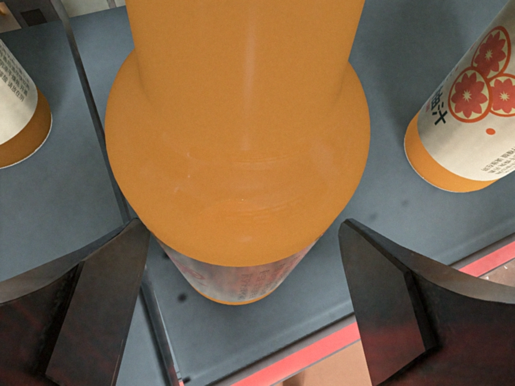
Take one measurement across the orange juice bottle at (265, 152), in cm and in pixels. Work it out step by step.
Actual size ≈ 5.4 cm
Endpoints: (107, 152), (368, 152)
Size in pixels = 368 − 107 = 261 px
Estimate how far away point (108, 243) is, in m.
0.108
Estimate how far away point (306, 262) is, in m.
0.195
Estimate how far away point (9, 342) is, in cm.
6.8
